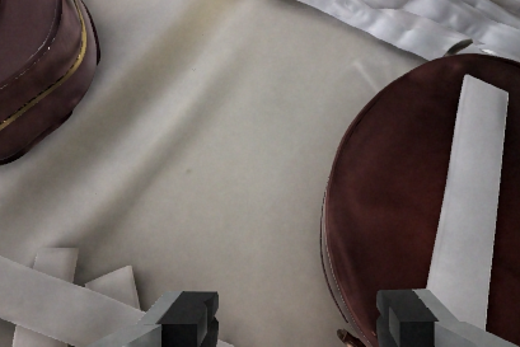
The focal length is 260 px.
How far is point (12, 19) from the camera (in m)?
0.204
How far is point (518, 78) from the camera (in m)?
0.198
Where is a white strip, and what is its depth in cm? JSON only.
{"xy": [467, 224], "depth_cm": 14.5}
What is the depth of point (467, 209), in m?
0.149
